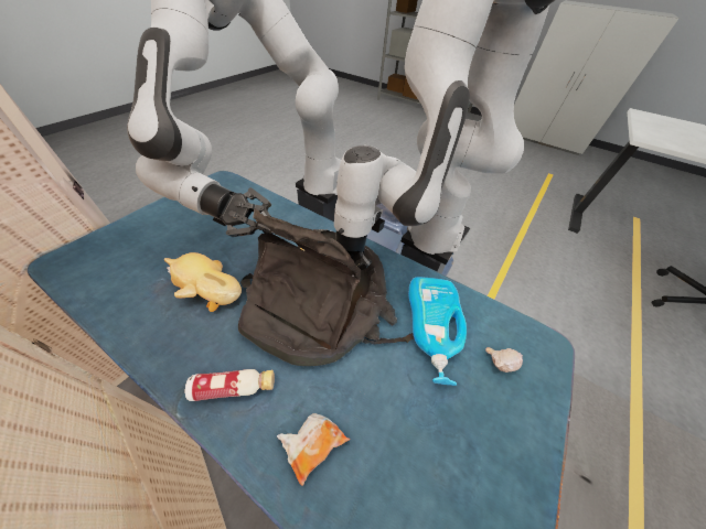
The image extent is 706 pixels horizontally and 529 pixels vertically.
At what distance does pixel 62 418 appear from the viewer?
1.641 feet

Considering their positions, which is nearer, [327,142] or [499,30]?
[499,30]

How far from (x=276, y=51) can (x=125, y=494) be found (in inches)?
43.33

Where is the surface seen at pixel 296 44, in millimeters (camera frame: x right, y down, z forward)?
(-156, -604, 757)

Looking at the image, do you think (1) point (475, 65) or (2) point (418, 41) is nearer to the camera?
(2) point (418, 41)

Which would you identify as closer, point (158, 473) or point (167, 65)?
point (167, 65)

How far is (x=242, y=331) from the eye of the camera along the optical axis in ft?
2.18

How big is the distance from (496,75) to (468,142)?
0.14 metres

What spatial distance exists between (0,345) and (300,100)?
0.81 m

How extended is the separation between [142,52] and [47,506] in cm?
78.2

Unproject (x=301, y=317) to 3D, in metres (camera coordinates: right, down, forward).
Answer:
(-0.131, 0.136, 0.704)

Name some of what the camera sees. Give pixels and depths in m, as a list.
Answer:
- yellow plush toy (203, 280): 0.701 m
- dark backpack (290, 321): 0.710 m
- blue pump detergent bottle (431, 327): 0.679 m

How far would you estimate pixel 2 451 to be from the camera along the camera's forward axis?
0.37 metres

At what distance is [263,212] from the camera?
2.153 ft

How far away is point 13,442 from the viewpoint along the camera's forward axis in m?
0.39

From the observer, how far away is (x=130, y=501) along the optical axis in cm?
56.0

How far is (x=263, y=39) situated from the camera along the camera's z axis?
75.2 cm

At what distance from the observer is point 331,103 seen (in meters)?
0.83
